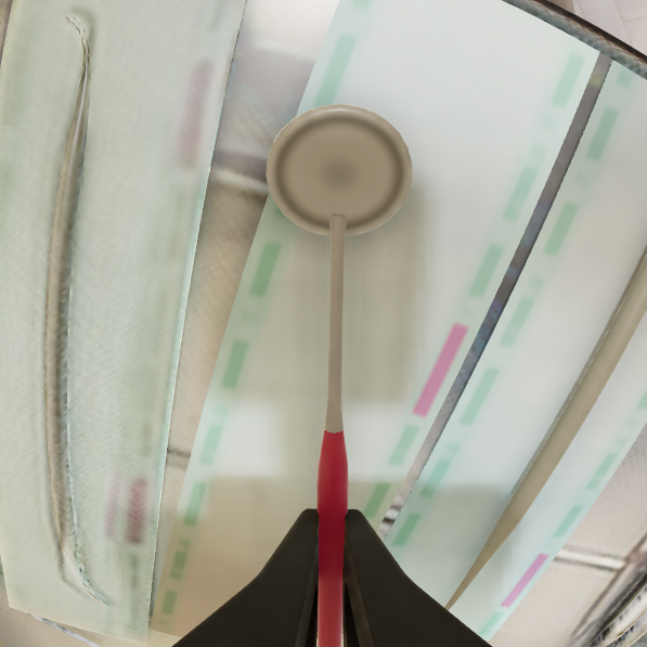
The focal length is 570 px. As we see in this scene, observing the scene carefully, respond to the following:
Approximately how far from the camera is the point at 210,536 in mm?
136

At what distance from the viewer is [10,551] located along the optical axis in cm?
14.1

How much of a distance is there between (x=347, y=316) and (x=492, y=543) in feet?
0.228

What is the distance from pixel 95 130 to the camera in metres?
0.101

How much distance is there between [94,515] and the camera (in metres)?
0.134

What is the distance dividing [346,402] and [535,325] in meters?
0.044

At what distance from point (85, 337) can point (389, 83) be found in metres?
0.081

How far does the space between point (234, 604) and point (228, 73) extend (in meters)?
0.089

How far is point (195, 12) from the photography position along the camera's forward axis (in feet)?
0.308

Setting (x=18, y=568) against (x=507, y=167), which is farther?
(x=18, y=568)

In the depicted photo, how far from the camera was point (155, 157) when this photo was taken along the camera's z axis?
103 millimetres

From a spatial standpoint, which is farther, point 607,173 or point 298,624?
point 607,173

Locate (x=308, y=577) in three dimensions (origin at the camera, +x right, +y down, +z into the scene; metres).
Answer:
(-0.002, 0.036, 0.075)

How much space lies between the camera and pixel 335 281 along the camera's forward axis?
88 mm

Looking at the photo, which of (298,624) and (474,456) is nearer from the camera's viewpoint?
(298,624)

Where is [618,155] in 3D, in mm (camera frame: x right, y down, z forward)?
(59, -35, 101)

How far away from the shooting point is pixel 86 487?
0.131 metres
